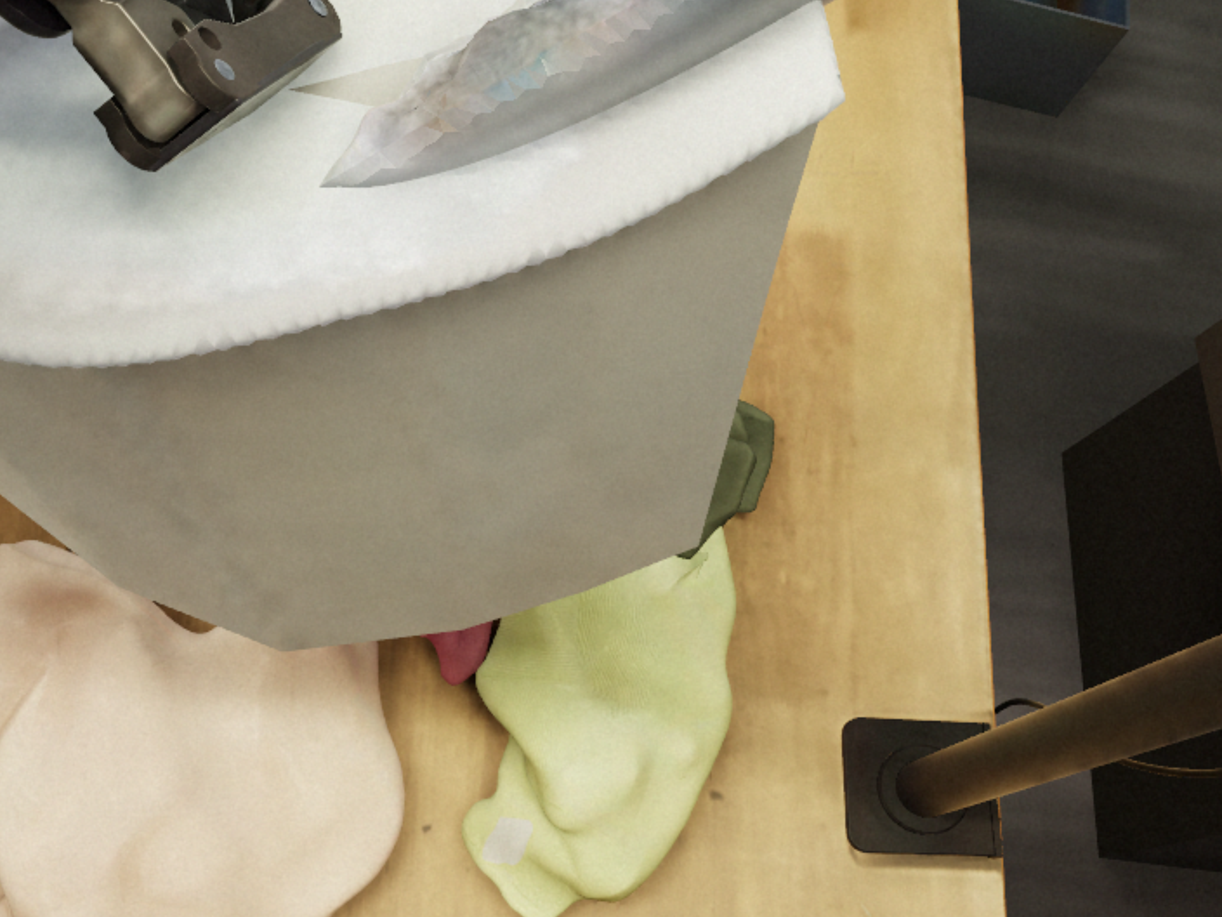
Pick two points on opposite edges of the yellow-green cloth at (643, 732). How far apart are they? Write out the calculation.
True size: about 11.1 cm
Edges: (498, 719), (723, 740)
Size in the image = sqrt((723 - 498)^2 + (740 - 719)^2) = 226 px
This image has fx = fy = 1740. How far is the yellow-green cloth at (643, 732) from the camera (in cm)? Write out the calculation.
Distance from the camera = focal length * true size / size in the image = 1740 * 11.1 / 226 = 85.5 cm
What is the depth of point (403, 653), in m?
0.863
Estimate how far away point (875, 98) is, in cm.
101.6
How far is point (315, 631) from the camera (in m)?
0.604
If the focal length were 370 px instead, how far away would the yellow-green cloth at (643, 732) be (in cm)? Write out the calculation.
Distance from the camera = focal length * true size / size in the image = 370 * 11.1 / 226 = 18.2 cm
